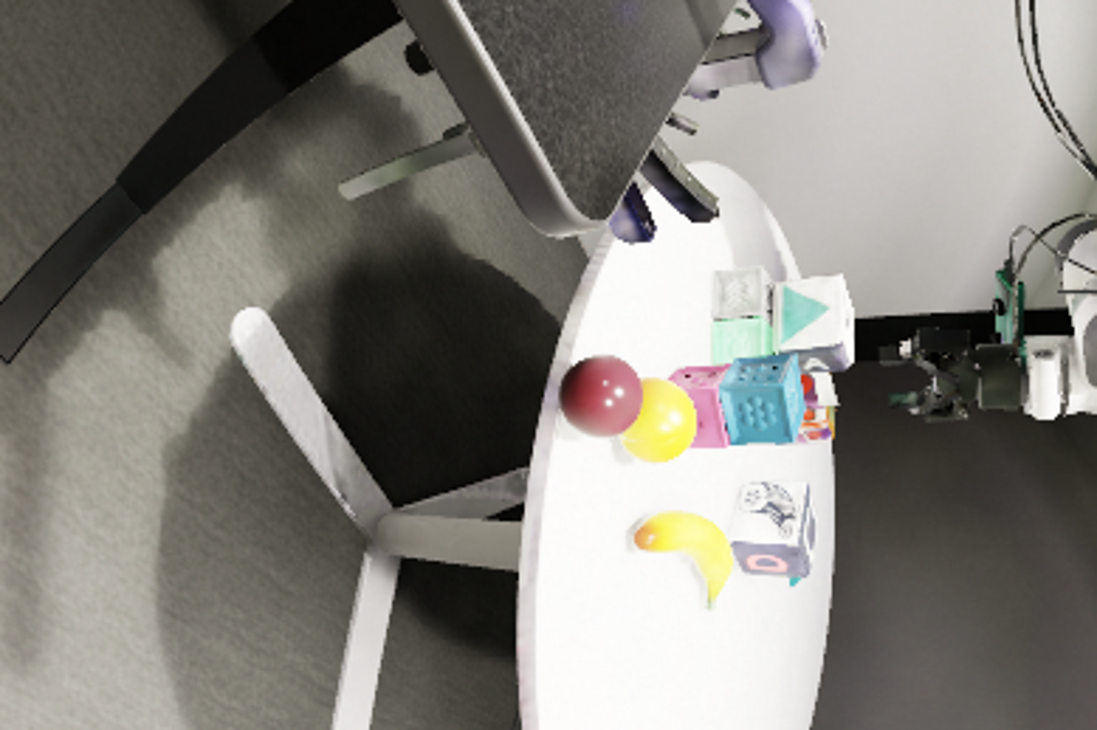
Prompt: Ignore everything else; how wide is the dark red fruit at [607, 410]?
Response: 5.0 cm

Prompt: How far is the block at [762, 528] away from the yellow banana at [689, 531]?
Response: 17.8 cm

